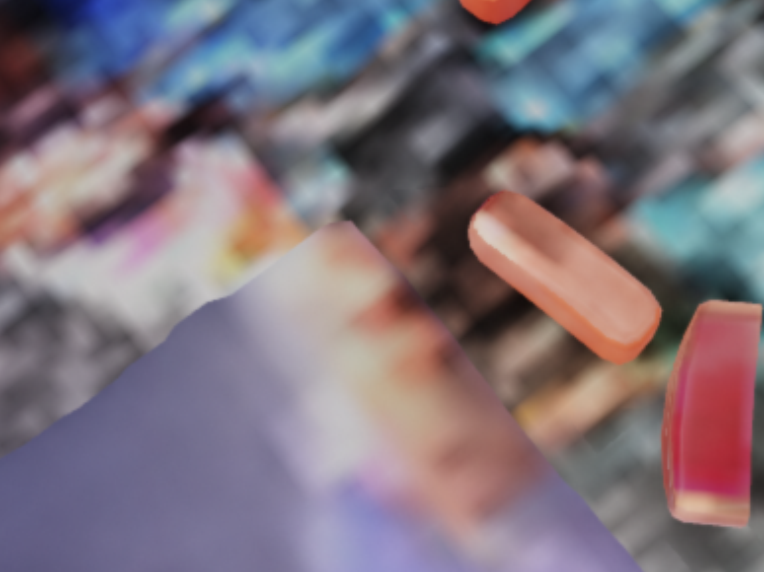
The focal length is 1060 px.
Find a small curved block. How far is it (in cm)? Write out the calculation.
Pixel: (705, 466)
Edge pixels: (702, 524), (716, 299)
Size in the image = √((716 − 702)² + (524 − 299)²) = 225 px
Actual size ≈ 3.3 cm
Distance from the camera = focal length × actual size ÷ size in the image = 1060 × 3.3 ÷ 225 = 15.5 cm
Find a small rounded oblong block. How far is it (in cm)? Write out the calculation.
Pixel: (581, 286)
Edge pixels: (480, 207), (649, 342)
Size in the image = √((649 − 480)² + (342 − 207)²) = 216 px
Actual size ≈ 3.3 cm
Distance from the camera = focal length × actual size ÷ size in the image = 1060 × 3.3 ÷ 216 = 16.2 cm
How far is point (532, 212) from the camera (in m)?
0.160
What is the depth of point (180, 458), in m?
0.175
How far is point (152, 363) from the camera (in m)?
0.179
